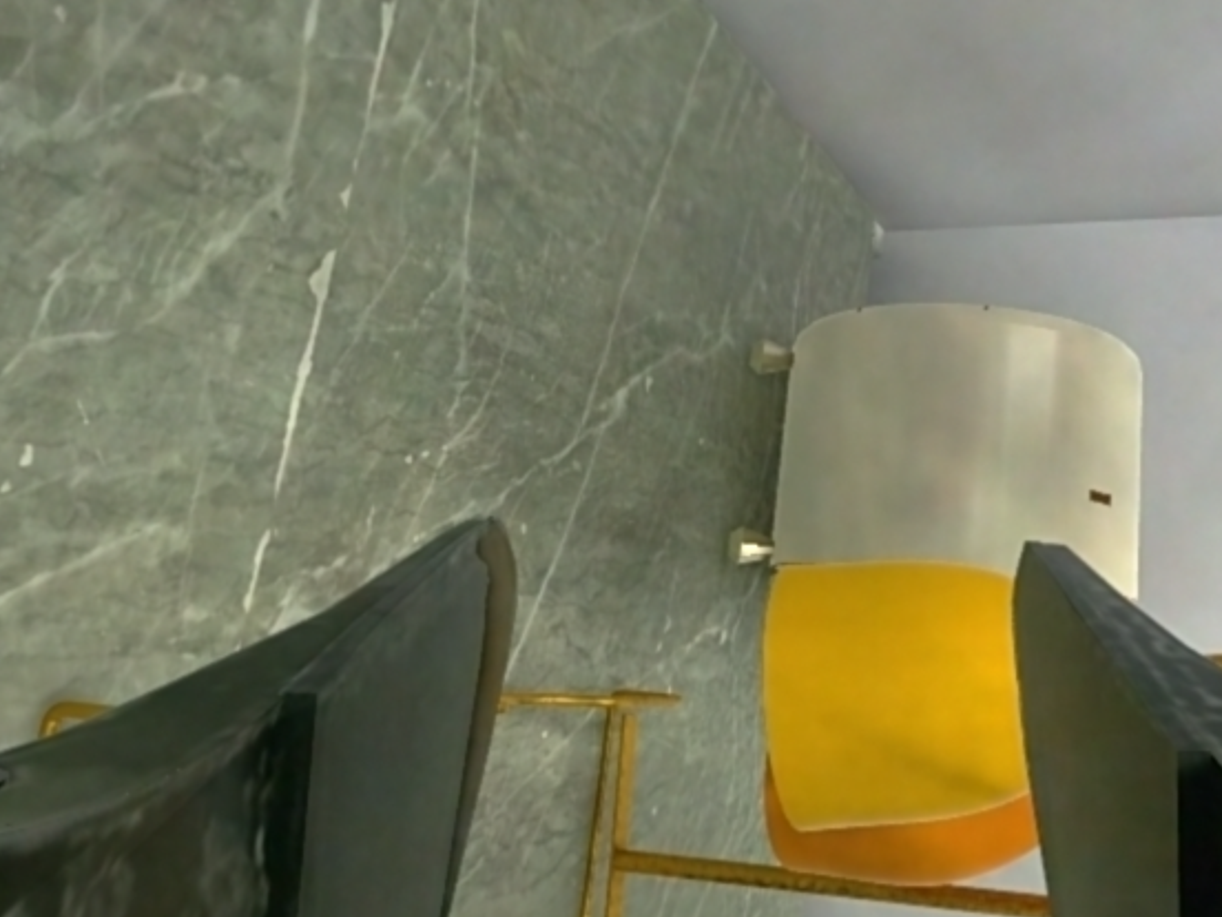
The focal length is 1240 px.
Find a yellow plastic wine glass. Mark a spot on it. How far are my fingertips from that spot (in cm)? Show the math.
Where the fingertips would meet: at (761, 513), depth ~ 14.2 cm
Yellow plastic wine glass: at (902, 723), depth ~ 35.7 cm
Ahead = object depth - fingertip depth = 35.7 - 14.2 = 21.5 cm
Right of the fingertips ~ 3.4 cm
Down from the fingertips ~ 9.4 cm
Total distance = sqrt(ahead**2 + right**2 + down**2) = sqrt(21.5**2 + 3.4**2 + 9.4**2) = 23.7 cm
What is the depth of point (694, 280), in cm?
79.1
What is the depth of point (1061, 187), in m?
1.035
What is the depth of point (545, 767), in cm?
63.5
